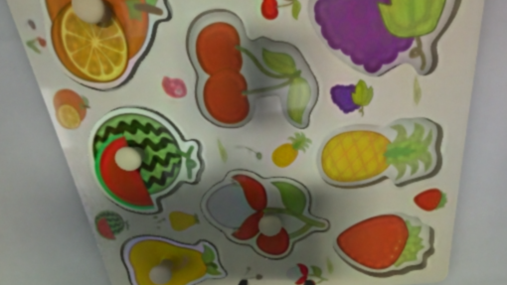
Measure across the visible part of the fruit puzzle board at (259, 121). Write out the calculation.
Physical span ≈ 22.3 cm
Endpoints: (51, 121), (466, 121)
Span in pixels = 466 - 51 = 415 px
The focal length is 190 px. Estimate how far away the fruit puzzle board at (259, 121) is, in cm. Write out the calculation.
Distance from the camera = focal length · physical span / span in pixels = 190 · 22.3 / 415 = 10.2 cm
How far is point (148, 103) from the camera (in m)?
0.099
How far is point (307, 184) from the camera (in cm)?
10.9
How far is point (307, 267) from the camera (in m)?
0.123
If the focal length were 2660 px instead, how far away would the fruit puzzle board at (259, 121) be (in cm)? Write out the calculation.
Distance from the camera = focal length · physical span / span in pixels = 2660 · 22.3 / 415 = 142.9 cm
